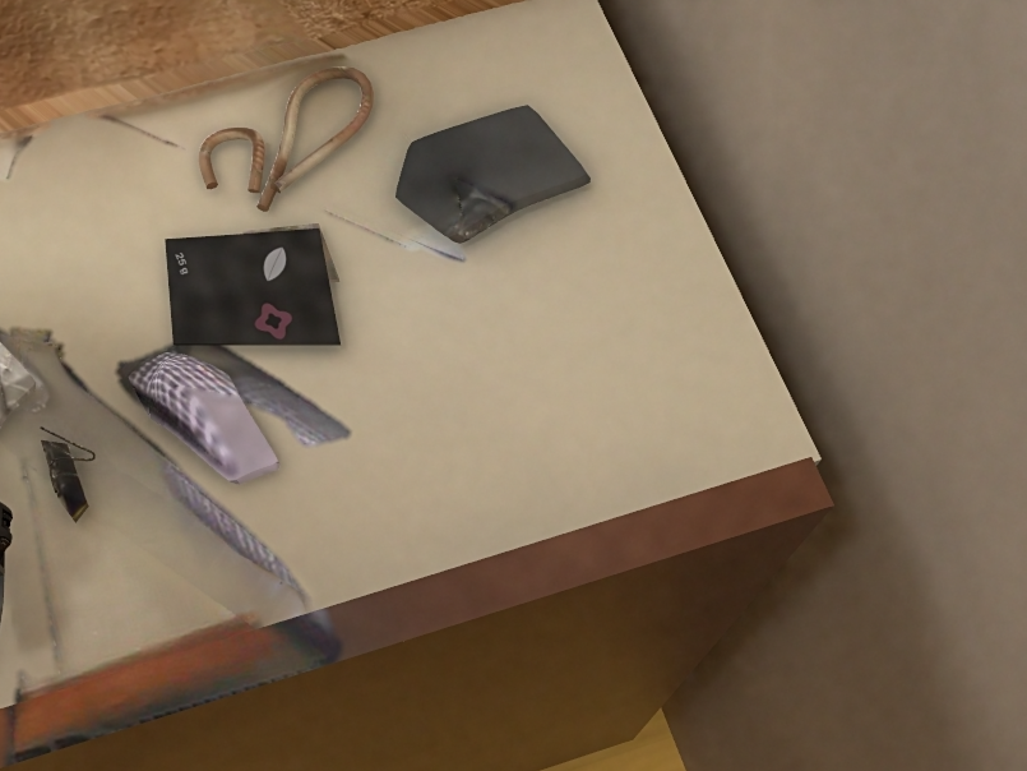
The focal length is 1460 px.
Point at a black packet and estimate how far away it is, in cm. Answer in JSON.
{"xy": [244, 301], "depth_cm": 88.1}
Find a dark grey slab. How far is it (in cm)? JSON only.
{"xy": [467, 160], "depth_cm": 91.1}
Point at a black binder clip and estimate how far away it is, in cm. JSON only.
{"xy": [68, 472], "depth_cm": 84.1}
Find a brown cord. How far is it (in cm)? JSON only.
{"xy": [301, 167], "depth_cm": 91.7}
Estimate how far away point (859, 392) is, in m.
0.851
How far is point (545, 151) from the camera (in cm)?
91.4
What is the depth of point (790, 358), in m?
0.934
